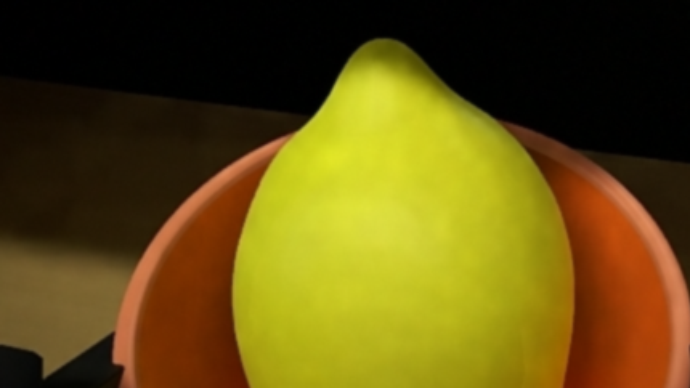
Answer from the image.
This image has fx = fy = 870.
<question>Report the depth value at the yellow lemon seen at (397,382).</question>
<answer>82 mm</answer>
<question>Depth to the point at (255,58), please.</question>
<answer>227 mm</answer>
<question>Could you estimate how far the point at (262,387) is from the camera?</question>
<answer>91 mm</answer>
